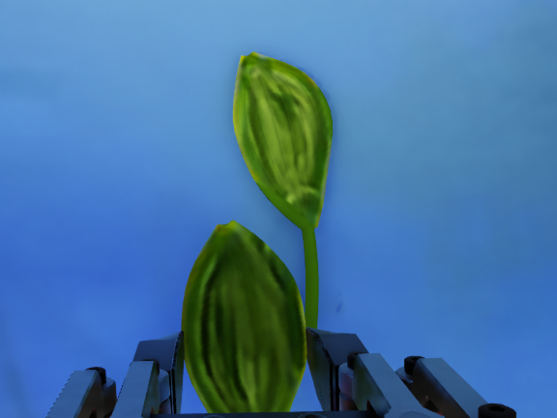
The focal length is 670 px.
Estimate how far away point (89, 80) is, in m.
0.303
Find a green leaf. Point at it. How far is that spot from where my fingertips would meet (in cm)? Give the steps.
Where the fingertips would meet: pixel (243, 335), depth ≈ 23.2 cm
Green leaf: pixel (228, 315), depth ≈ 22.6 cm
Ahead = object depth - fingertip depth = 22.6 - 23.2 = -0.6 cm
Right of the fingertips ≈ -0.5 cm
Down from the fingertips ≈ -0.8 cm
Total distance = √(ahead² + right² + down²) = √((-0.6)² + (-0.5)² + (-0.8)²) = 1.1 cm
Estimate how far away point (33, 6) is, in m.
0.312
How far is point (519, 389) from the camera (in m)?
0.269
